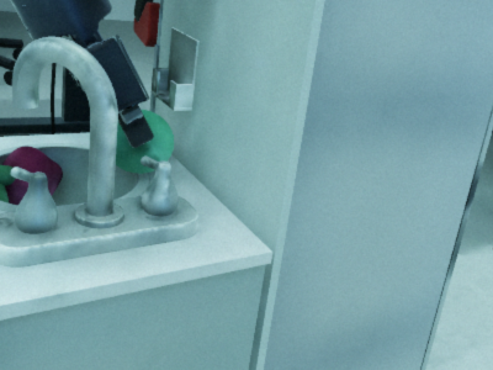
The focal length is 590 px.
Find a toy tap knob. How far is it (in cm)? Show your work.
Position in the image: (32, 216)
Edge pixels: (33, 172), (37, 234)
Size in pixels = sqrt((37 - 33)^2 + (234 - 172)^2) = 62 px
Physical size ≈ 4.5 cm
Distance from the camera = focal length * physical size / size in pixels = 590 * 4.5 / 62 = 42.8 cm
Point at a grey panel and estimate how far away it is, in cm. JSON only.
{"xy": [155, 48], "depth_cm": 67.7}
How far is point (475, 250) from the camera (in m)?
1.541
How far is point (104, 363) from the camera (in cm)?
44.2
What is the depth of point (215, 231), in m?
0.507
